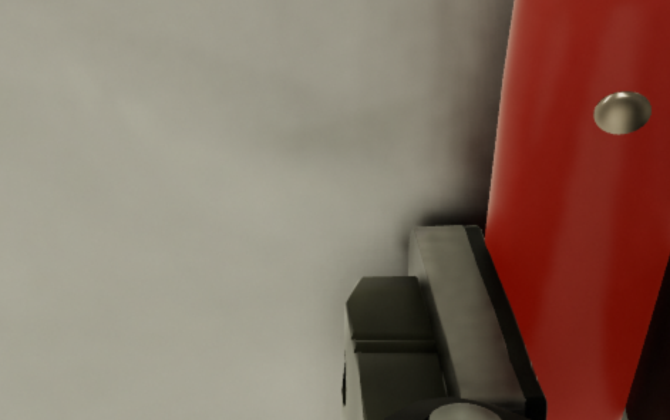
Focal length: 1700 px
The z-distance from the camera to the red-handled knife located at (619, 60) is 137 millimeters.
The Euclidean distance from the red-handled knife located at (619, 60) to the point at (426, 225) measures 35 millimeters.
From the lens, the point at (90, 413) is about 181 millimeters away.
In camera coordinates, the point at (286, 343) has a depth of 176 millimeters.
Seen from the camera, the point at (188, 291) lies at a depth of 170 millimeters.
The 3D distance between the point at (47, 299) and the point at (188, 291) comes to 14 millimeters.
From where the picture was taken, the point at (586, 208) is about 148 millimeters away.
The distance from the point at (480, 87) to the point at (586, 208) is 15 millimeters.
